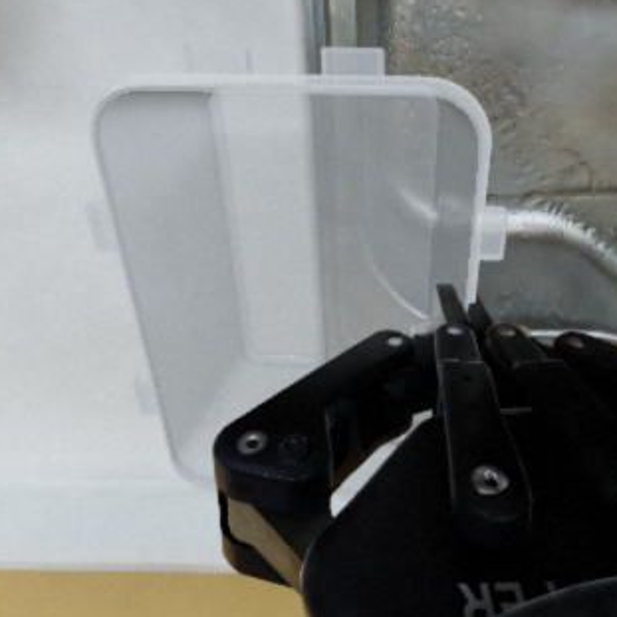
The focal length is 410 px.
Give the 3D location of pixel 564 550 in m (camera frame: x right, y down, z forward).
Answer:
(0.042, 0.035, 0.068)

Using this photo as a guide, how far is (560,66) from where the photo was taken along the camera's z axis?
1.053 feet

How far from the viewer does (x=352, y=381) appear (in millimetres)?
107

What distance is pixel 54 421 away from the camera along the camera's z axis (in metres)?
0.425

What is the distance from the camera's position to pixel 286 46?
0.205 meters

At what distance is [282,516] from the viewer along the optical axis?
0.089 meters

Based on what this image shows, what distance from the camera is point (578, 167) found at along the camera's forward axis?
37.5cm

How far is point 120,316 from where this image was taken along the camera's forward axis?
344mm

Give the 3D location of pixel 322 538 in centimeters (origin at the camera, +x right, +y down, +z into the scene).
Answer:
(0.5, 3.4, 7.8)

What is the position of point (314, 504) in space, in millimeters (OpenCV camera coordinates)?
(4, 32, 88)

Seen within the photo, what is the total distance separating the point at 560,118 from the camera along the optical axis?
35.0 cm

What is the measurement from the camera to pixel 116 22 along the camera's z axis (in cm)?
21.8
